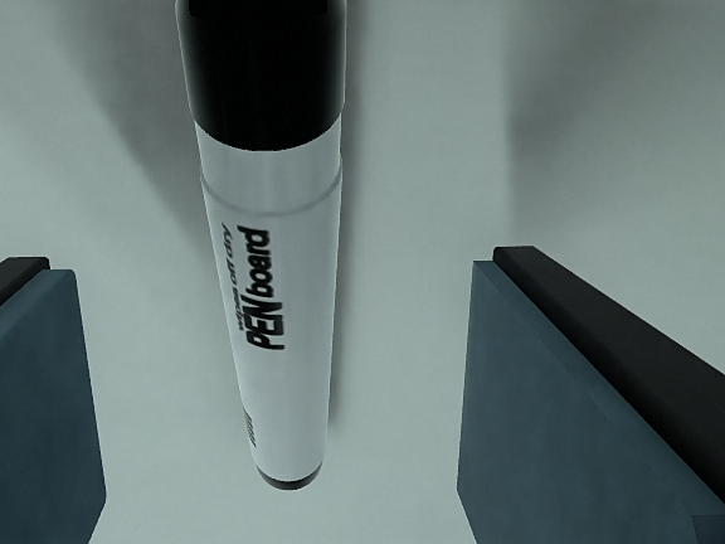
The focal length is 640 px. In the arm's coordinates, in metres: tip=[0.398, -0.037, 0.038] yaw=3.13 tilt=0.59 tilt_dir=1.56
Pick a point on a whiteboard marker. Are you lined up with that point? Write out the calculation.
Whiteboard marker: at (263, 258)
Where the gripper would land: (276, 281)
Gap right in the picture ~ -0.001 m
Gap up in the picture ~ 0.004 m
Picture right, in the arm's axes = (cos(yaw), sin(yaw)) = (cos(3.13), sin(3.13)) = (-1.000, 0.012)
Picture up, in the arm's axes = (-sin(yaw), cos(yaw)) = (-0.012, -1.000)
Move = gap right * picture right + gap up * picture up = -0.001 * (-1.000, 0.012) + 0.004 * (-0.012, -1.000) = (0.001, -0.004) m
Target = tip + move = (0.398, -0.037) + (0.001, -0.004) = (0.399, -0.041) m
Length of the move = sqrt(0.001**2 + (-0.004)**2) = 0.004 m
Lined up (within 0.02 m)? 0.004 < 0.02, so yes
